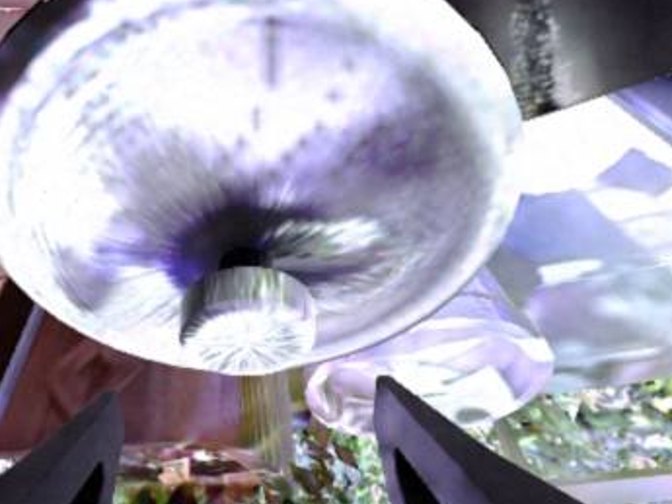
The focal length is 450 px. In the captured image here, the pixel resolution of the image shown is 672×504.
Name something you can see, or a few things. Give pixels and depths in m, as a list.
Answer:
- round lid (273, 203): 0.131 m

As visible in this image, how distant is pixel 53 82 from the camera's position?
103 mm

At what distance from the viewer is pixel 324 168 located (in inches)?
4.98

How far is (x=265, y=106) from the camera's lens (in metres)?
0.112

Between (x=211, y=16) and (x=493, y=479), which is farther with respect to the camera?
(x=211, y=16)

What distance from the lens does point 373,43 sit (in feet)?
0.370

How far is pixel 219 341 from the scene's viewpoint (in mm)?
125

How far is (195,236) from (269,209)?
0.082 ft

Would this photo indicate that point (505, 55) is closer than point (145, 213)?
No

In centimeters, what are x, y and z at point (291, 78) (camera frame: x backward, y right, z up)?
(-11.0, -1.2, 4.4)

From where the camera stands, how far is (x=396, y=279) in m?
0.172

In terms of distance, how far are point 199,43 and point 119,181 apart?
4.5cm

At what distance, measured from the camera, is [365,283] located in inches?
6.56

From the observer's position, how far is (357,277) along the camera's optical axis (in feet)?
0.534

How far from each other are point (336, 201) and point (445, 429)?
7.0 cm

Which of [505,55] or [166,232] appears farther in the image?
[505,55]

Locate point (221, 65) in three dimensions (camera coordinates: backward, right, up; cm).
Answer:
(-10.5, -2.9, 4.7)

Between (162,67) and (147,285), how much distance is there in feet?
0.255
